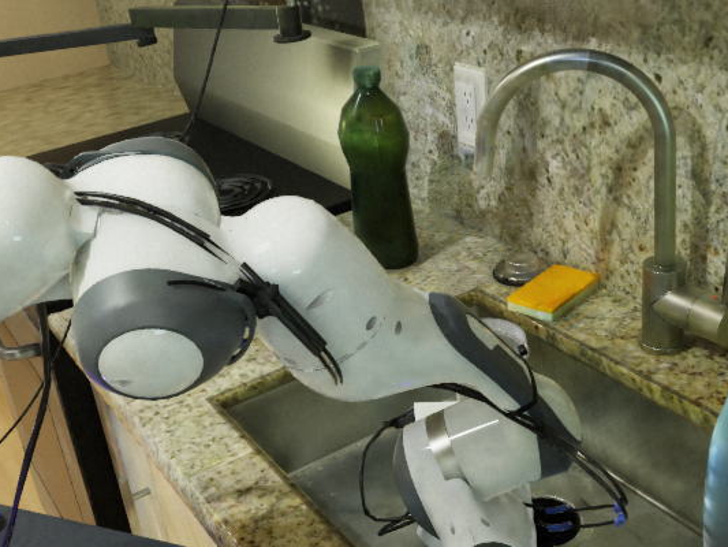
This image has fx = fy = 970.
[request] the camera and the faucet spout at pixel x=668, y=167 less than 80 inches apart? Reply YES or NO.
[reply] YES.
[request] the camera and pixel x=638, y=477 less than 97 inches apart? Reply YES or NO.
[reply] YES.
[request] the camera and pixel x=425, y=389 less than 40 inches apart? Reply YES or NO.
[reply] NO.
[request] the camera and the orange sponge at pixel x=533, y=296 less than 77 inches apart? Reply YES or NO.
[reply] YES.
